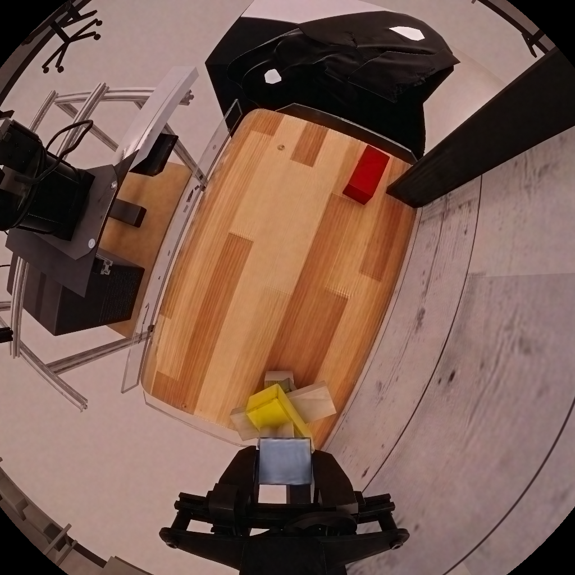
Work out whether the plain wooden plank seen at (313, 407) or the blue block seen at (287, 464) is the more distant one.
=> The plain wooden plank.
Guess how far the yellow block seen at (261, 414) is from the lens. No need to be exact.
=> 17 cm.
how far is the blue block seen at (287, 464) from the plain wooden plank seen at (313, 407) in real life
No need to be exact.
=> 9 cm.
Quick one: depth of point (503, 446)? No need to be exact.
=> 7 cm.
